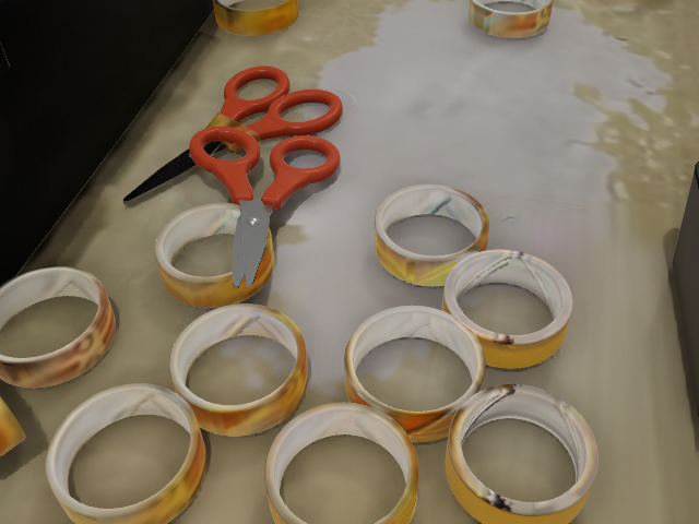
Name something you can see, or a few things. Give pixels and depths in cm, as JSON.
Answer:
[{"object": "orange scissors", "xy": [271, 126], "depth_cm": 28.5}]

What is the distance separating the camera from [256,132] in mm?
282

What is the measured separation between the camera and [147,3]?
0.945 ft

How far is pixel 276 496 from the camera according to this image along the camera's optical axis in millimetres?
172

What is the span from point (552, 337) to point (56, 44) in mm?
173

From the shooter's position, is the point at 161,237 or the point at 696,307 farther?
the point at 161,237

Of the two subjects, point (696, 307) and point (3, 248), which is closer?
point (696, 307)

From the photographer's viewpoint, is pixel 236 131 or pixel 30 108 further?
pixel 236 131

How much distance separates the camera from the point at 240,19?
33.6 centimetres

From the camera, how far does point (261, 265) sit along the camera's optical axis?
22.7cm

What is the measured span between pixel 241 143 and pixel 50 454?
0.132m

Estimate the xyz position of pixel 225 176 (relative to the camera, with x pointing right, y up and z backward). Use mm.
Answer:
(-41, 29, -250)

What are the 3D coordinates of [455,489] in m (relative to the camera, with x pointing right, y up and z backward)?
(0.026, -0.055, -0.181)

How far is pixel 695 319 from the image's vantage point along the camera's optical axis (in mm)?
204

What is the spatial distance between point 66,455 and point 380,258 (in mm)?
107

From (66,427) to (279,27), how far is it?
0.218 meters

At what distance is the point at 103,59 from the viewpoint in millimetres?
263

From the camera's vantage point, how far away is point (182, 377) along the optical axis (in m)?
0.205
